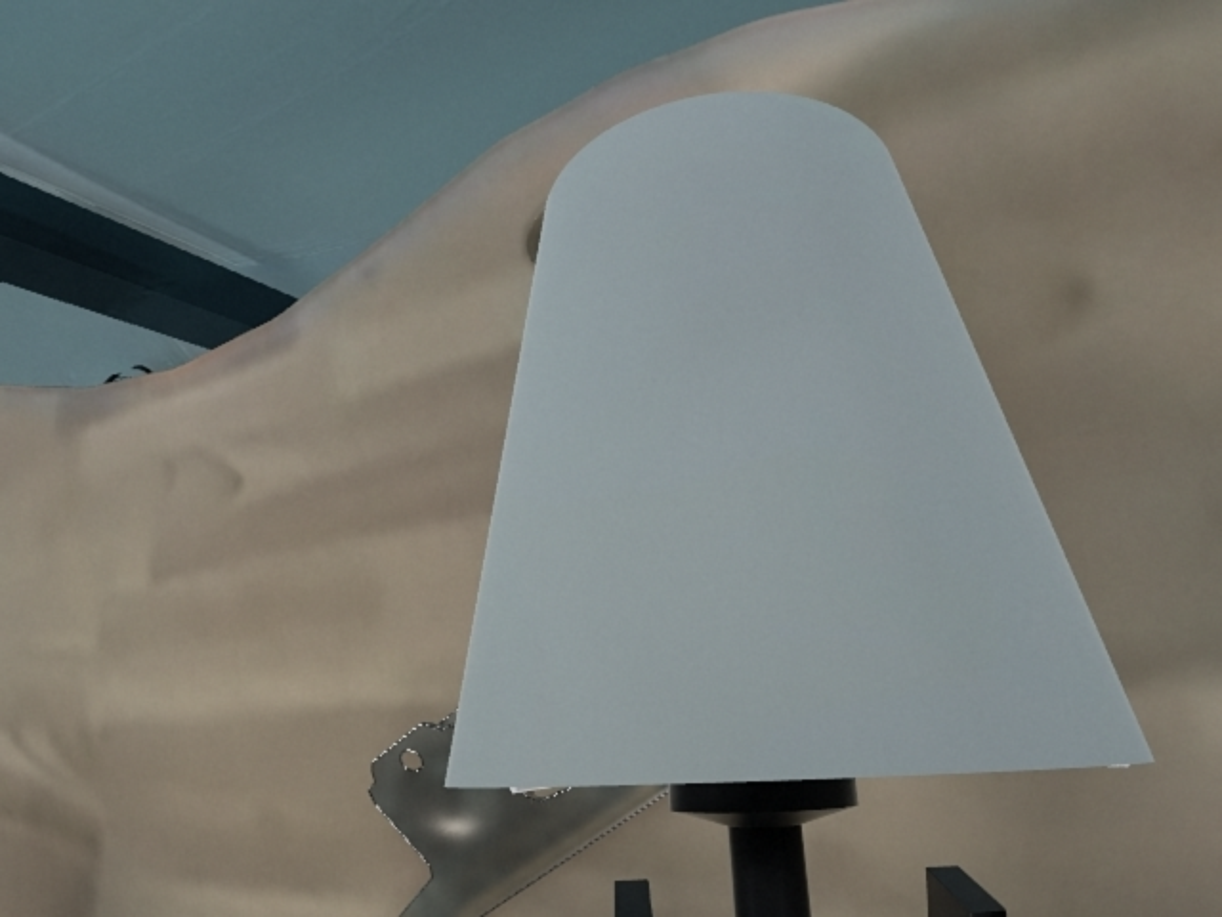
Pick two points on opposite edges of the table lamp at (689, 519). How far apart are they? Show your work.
Physical size ≈ 17.3 cm
Edges: (548, 195), (819, 817)
Apparent size = √((819 - 548)² + (817 - 195)²) = 678 px
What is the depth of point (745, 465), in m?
0.157
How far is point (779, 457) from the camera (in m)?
0.157
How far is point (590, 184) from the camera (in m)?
0.220
